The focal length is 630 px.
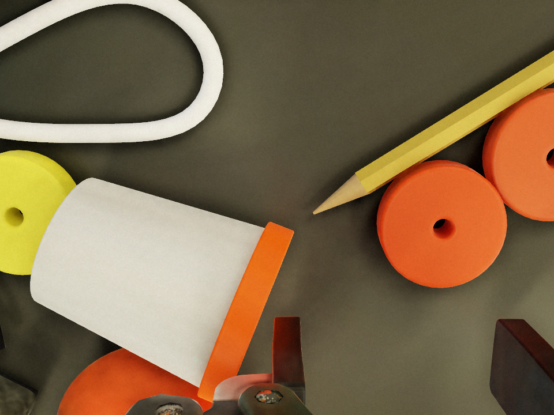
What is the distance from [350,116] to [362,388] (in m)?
0.085

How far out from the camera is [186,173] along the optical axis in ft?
0.595

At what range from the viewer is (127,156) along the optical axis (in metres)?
0.180

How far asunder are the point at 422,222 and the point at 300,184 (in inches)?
1.41

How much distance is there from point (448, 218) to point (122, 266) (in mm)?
87

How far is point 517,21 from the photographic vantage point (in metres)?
0.169

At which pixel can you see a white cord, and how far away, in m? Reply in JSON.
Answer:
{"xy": [31, 20], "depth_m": 0.166}

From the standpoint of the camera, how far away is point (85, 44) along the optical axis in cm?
17.3

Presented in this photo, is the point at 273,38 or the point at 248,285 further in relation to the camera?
the point at 273,38

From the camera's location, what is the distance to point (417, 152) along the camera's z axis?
0.171 metres

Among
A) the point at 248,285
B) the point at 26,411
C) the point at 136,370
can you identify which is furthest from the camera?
the point at 26,411

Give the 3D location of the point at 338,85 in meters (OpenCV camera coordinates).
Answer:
(0.017, -0.034, 0.174)

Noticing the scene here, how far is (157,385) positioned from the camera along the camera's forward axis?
0.165 metres

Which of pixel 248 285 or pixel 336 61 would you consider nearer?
pixel 248 285

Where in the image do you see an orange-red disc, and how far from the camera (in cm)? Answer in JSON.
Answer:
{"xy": [465, 214], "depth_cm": 17.2}

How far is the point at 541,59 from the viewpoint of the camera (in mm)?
166

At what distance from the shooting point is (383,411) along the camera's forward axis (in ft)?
0.655

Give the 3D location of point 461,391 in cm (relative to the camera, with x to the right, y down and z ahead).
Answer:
(5.8, 5.7, 19.7)

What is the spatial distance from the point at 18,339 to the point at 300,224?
0.316 ft
